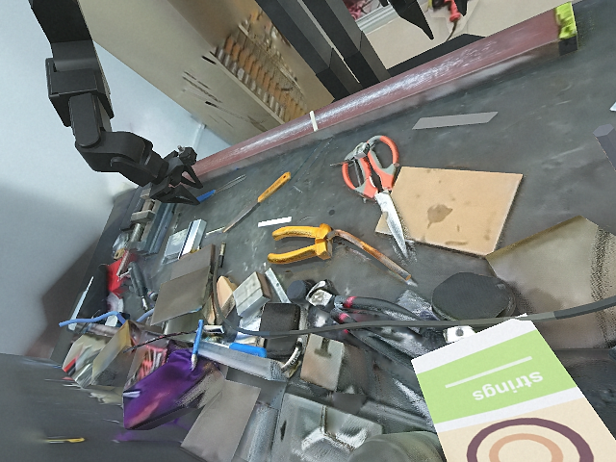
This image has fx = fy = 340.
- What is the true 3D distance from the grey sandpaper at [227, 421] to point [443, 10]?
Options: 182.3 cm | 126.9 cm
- 182.3 cm
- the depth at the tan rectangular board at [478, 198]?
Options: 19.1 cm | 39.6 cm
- 39.6 cm
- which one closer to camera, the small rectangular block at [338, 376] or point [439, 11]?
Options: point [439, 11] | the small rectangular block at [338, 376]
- the small rectangular block at [338, 376]
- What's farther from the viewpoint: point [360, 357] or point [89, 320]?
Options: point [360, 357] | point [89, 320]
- point [89, 320]
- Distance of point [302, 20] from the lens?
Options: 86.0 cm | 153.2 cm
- 86.0 cm
